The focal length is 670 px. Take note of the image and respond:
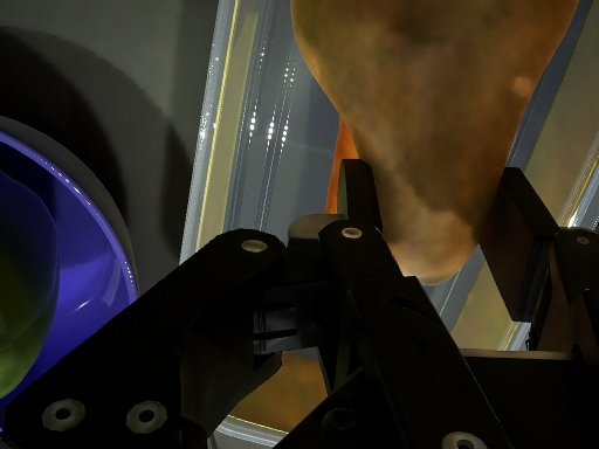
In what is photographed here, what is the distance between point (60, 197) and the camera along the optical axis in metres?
0.277

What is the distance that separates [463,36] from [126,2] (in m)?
0.146

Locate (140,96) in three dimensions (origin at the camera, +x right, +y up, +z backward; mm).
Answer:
(-60, 49, -255)

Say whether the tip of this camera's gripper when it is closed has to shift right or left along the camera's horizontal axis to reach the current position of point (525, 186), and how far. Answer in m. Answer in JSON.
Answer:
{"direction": "right", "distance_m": 0.020}

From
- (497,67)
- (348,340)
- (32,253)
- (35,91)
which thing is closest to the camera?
(348,340)

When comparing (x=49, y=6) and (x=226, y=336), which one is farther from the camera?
(x=49, y=6)

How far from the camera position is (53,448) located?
0.077 meters

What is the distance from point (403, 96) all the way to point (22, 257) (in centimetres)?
13.7

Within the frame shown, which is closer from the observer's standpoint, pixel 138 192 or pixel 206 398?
pixel 206 398

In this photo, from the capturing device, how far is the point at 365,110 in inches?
6.00

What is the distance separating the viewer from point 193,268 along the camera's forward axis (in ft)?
0.369

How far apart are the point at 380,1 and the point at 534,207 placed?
55 mm

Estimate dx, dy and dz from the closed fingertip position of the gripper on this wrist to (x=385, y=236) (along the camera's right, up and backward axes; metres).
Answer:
(-0.011, -0.009, 0.009)

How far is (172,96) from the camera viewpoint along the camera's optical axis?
0.833 ft

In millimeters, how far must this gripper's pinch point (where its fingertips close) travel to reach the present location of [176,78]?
121

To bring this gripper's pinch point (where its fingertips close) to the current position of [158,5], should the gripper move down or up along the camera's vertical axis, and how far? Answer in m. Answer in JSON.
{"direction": "up", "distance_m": 0.072}

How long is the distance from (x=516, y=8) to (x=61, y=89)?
0.180m

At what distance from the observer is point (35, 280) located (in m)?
0.219

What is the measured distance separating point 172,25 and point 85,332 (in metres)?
0.141

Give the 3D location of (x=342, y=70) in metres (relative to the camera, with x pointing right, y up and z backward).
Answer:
(0.010, 0.035, -0.152)

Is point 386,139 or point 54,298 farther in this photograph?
point 54,298

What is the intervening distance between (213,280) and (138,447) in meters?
0.035

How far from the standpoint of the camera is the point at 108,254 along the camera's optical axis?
0.287m

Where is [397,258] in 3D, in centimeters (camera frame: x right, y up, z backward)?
(2.4, -0.8, -16.3)

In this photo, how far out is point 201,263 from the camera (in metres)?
0.114

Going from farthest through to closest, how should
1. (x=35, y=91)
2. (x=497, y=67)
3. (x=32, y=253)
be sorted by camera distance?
(x=35, y=91) > (x=32, y=253) > (x=497, y=67)

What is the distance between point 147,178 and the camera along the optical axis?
271mm
